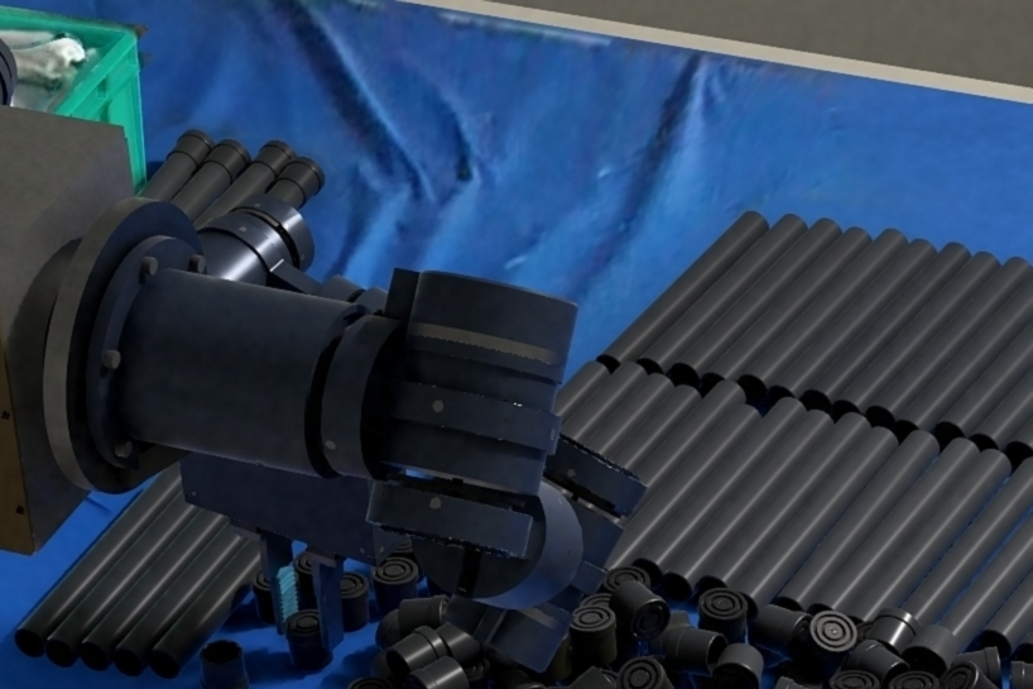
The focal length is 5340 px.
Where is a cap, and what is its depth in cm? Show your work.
Position in the image: (306, 649)
Opposite edges: (297, 611), (316, 669)
Span in pixels = sqrt((316 - 297)^2 + (669 - 611)^2) = 61 px
Actual span: about 4.2 cm
Depth = focal length * actual span / span in pixels = 5340 * 4.2 / 61 = 367.7 cm
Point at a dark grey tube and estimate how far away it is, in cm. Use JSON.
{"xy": [1007, 508], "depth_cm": 367.6}
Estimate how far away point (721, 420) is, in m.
3.81
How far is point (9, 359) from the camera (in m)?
3.09
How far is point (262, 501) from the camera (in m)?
3.56
